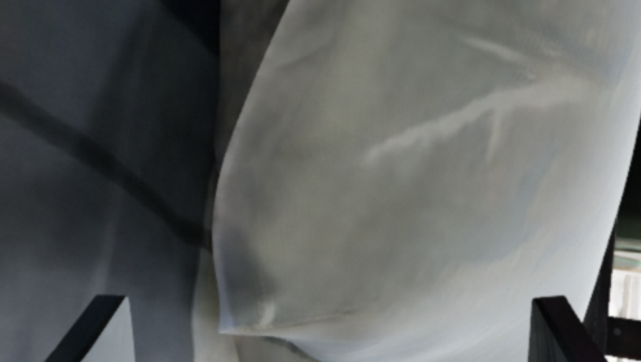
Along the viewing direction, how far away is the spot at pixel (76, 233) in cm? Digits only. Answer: 25.5
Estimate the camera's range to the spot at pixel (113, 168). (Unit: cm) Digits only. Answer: 27.8
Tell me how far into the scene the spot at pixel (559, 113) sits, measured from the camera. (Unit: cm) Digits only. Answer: 29.8
